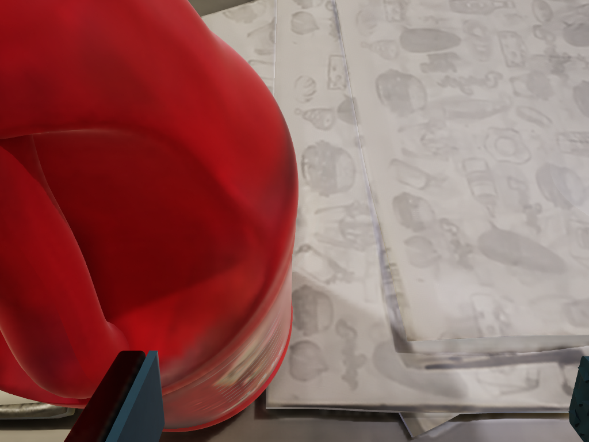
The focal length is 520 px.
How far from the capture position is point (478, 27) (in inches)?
18.02

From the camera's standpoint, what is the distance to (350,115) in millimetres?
411

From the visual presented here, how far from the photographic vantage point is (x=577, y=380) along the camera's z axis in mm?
119

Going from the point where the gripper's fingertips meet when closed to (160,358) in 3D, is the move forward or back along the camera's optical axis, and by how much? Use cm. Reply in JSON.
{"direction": "forward", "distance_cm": 3.7}

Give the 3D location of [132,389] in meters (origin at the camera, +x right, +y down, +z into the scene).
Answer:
(-0.032, 0.034, 0.104)

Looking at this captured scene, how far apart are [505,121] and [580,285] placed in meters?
0.143

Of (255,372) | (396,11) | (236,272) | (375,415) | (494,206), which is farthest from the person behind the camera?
(396,11)

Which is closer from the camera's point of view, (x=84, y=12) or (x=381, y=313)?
(x=84, y=12)

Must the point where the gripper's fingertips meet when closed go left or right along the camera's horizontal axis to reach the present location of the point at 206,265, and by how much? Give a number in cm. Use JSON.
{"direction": "left", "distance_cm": 4.3}

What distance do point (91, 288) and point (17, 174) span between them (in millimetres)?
40

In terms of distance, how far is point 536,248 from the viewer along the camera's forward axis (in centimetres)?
36.2

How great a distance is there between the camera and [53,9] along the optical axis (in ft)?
0.296

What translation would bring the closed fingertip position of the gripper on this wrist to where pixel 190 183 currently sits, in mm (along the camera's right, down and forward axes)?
(-43, -48, 10)

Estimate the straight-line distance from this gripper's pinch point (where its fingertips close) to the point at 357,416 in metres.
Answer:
0.215

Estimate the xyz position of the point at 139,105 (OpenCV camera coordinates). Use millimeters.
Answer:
(-31, -23, 103)

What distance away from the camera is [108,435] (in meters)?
0.091

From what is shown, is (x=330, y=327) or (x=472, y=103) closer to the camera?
(x=330, y=327)

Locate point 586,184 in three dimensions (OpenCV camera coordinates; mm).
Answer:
(221, -28, 393)

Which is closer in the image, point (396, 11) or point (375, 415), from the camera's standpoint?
point (375, 415)

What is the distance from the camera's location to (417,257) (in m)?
0.351

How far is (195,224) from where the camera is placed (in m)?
0.147

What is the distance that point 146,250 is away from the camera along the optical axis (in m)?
0.154

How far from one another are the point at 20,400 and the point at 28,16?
29.2cm

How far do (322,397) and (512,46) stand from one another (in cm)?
34.0

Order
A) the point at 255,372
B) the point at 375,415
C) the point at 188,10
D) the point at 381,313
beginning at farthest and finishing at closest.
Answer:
the point at 381,313 → the point at 375,415 → the point at 255,372 → the point at 188,10

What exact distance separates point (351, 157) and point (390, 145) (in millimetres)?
32

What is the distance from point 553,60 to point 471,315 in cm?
25.6
